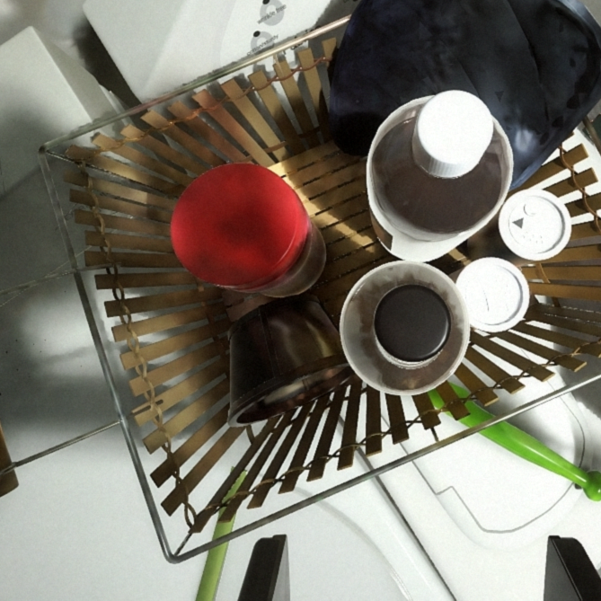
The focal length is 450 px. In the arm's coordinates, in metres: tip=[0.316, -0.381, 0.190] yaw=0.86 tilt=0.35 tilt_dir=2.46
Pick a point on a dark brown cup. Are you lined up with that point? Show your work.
Dark brown cup: at (265, 375)
Where the gripper would land: (382, 388)
Gap right in the image ≈ -0.070 m
Gap up in the image ≈ 0.022 m
Image right, in the arm's axes = (cos(yaw), sin(yaw)) = (cos(0.86), sin(0.86)) = (0.652, 0.758)
Image up, in the arm's axes = (-sin(yaw), cos(yaw)) = (-0.758, 0.652)
Move = gap right * image right + gap up * image up = -0.070 * (0.652, 0.758) + 0.022 * (-0.758, 0.652) = (-0.062, -0.039) m
New position = tip + move = (0.316, -0.381) + (-0.062, -0.039) = (0.254, -0.420) m
Length of the move = sqrt((-0.062)^2 + (-0.039)^2) = 0.073 m
Lined up (within 0.02 m)? 0.073 >= 0.02, so no
